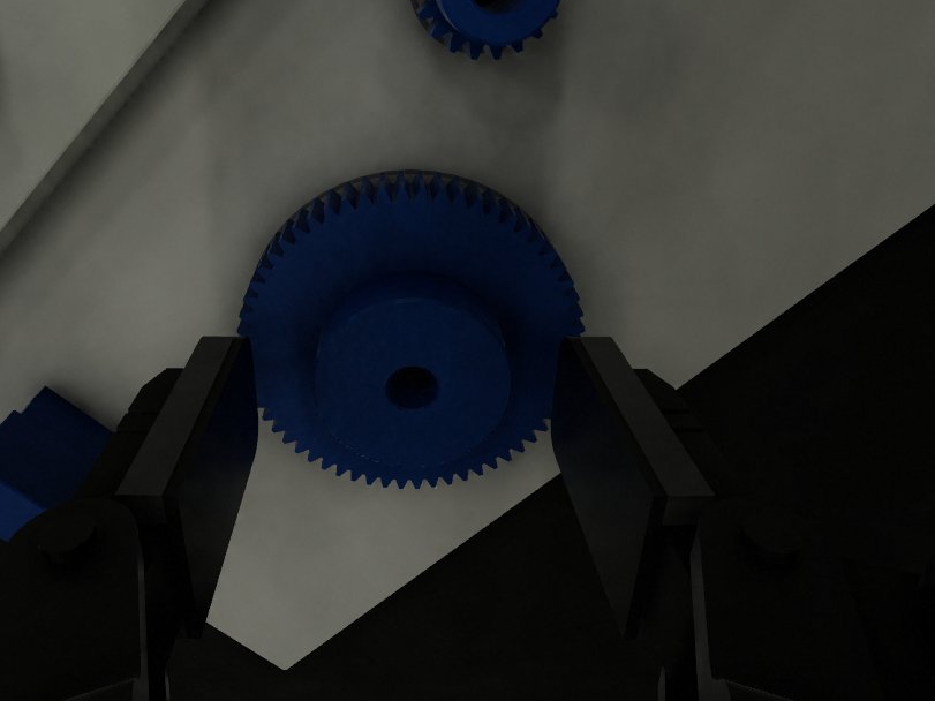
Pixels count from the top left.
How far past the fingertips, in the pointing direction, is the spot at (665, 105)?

approximately 2.5 centimeters

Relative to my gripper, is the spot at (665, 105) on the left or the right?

right

